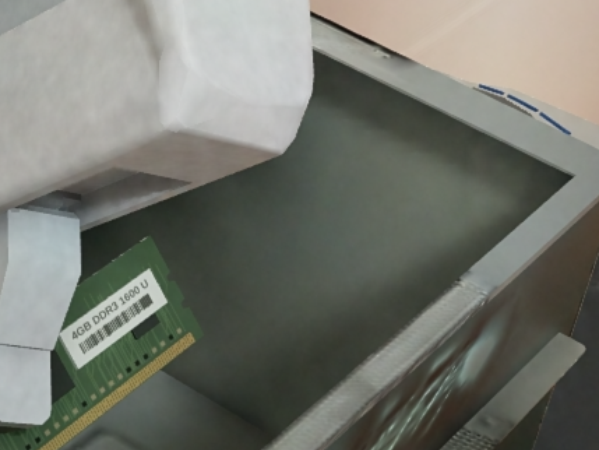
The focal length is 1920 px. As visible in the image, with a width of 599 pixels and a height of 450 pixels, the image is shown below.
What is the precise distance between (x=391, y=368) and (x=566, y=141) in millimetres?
128

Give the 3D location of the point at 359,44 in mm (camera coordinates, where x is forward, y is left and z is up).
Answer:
(606, -19, 57)

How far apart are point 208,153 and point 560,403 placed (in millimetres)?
326

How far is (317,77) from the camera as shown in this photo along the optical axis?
626 millimetres

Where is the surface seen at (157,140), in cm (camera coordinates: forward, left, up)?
(39.4, 2.9, 1.7)

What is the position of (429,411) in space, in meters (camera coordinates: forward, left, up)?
(0.523, -0.035, -0.050)

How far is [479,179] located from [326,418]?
164mm

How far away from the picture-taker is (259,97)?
1.299 ft

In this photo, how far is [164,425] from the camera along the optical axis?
0.706m

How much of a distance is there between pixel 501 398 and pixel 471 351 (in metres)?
0.047

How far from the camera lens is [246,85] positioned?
1.293 ft

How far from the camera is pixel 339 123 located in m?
0.630

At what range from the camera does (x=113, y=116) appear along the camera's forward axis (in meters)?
0.399

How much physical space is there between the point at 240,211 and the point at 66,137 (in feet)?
0.862

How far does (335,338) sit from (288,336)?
2.1cm

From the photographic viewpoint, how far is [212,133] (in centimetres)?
39.4

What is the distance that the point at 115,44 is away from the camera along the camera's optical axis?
40.3 centimetres

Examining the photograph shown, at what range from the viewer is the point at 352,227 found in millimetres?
646
